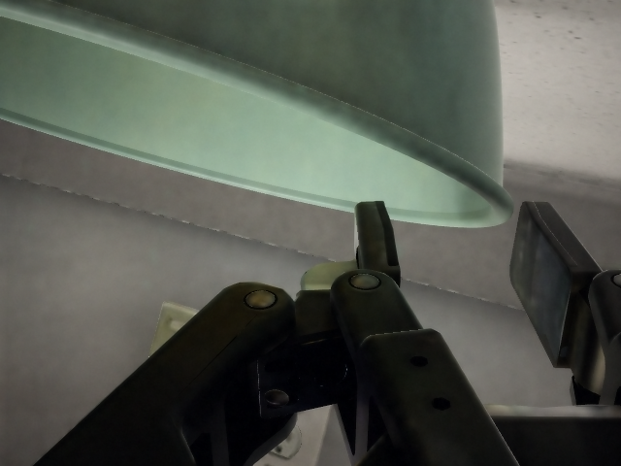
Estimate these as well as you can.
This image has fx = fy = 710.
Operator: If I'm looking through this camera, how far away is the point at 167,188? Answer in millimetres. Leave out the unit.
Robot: 648
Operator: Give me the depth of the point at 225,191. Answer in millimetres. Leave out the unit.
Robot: 626
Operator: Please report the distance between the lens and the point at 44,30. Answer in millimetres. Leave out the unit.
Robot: 216
